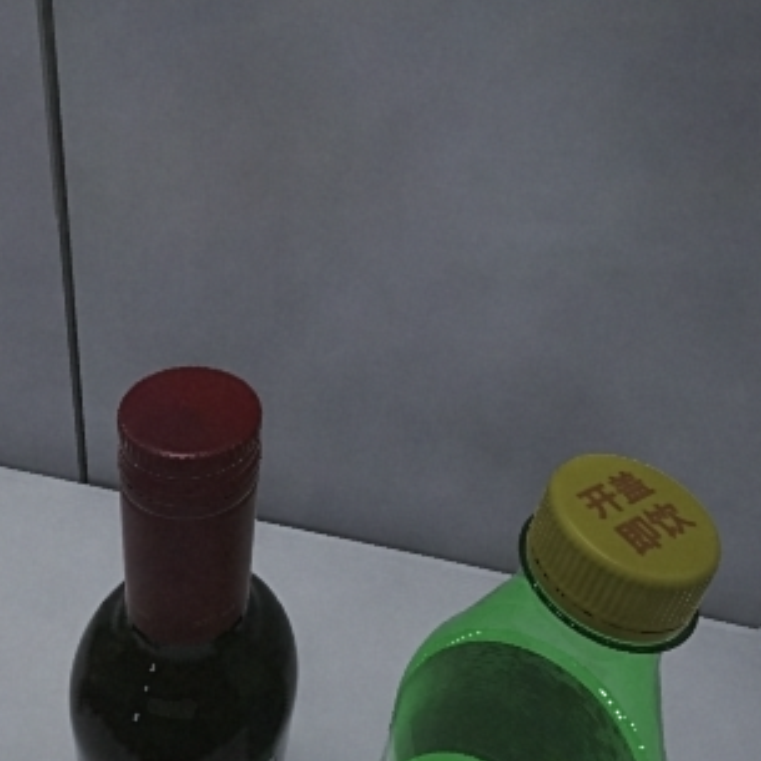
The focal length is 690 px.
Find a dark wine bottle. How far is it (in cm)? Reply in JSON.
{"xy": [208, 712], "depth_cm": 16.2}
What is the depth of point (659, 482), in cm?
12.9
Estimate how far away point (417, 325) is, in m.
0.330
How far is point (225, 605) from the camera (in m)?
0.158
